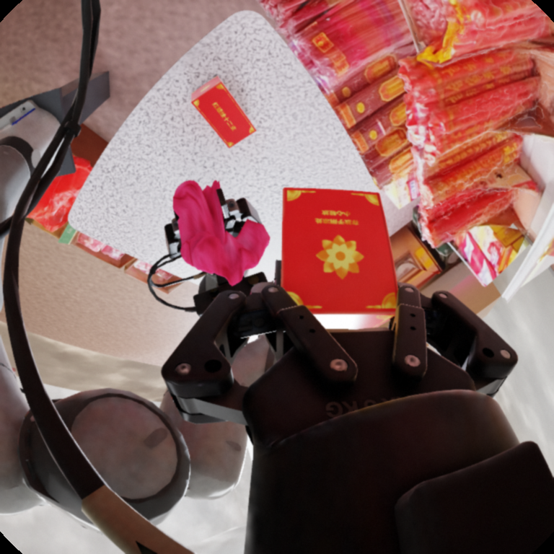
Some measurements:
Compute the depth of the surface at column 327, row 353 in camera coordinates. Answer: Approximately 7.9 centimetres.
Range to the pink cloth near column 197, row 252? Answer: Roughly 21.0 centimetres.
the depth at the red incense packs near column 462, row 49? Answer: Looks like 25.9 centimetres.
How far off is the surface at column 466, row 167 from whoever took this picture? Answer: I'd estimate 60.9 centimetres.
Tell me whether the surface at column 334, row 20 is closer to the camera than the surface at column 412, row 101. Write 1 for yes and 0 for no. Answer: 0
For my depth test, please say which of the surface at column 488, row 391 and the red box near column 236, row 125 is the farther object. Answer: The red box near column 236, row 125 lies farther out.
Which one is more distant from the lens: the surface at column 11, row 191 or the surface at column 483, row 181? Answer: The surface at column 483, row 181 is the farther one.
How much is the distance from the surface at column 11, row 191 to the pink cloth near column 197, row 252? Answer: Best guess: 34.2 centimetres.
